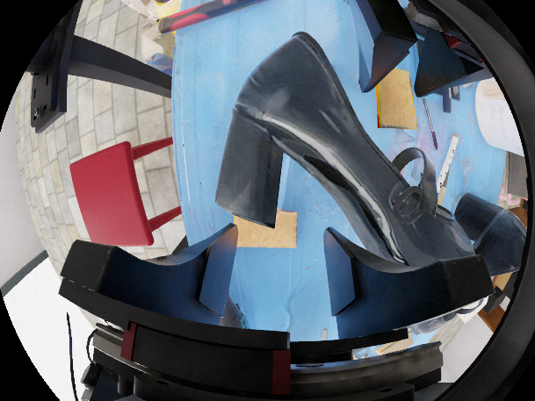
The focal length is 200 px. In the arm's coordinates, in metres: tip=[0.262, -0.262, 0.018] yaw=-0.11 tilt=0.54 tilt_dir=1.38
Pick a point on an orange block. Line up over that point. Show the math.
Orange block: pixel (400, 111)
Spot straight below the gripper: (279, 213)
Offset right in the image ≈ 0.099 m
Offset up in the image ≈ 0.093 m
Image right, in the arm's axes = (cos(yaw), sin(yaw)) = (cos(-0.11), sin(-0.11)) = (0.994, -0.110)
Image up, in the arm's axes = (-sin(yaw), cos(yaw)) = (0.110, 0.994)
Move = offset right × image right + offset up × image up = 0.099 × (0.994, -0.110) + 0.093 × (0.110, 0.994) = (0.109, 0.082) m
New position = tip + move = (0.262, -0.262) + (0.109, 0.082) = (0.371, -0.180) m
Distance to move = √(0.109² + 0.082²) = 0.136 m
Lined up before the move (within 0.02 m)? 0.136 ≥ 0.02, so no
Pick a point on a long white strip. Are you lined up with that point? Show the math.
Long white strip: pixel (450, 157)
Spot straight below the gripper: (279, 213)
Offset right in the image ≈ 0.174 m
Offset up in the image ≈ 0.063 m
Image right, in the arm's axes = (cos(yaw), sin(yaw)) = (cos(-0.11), sin(-0.11)) = (0.994, -0.110)
Image up, in the arm's axes = (-sin(yaw), cos(yaw)) = (0.110, 0.994)
Move = offset right × image right + offset up × image up = 0.174 × (0.994, -0.110) + 0.063 × (0.110, 0.994) = (0.180, 0.043) m
New position = tip + move = (0.262, -0.262) + (0.180, 0.043) = (0.442, -0.219) m
Distance to move = √(0.180² + 0.043²) = 0.185 m
Lined up (within 0.02 m)? 0.185 ≥ 0.02, so no
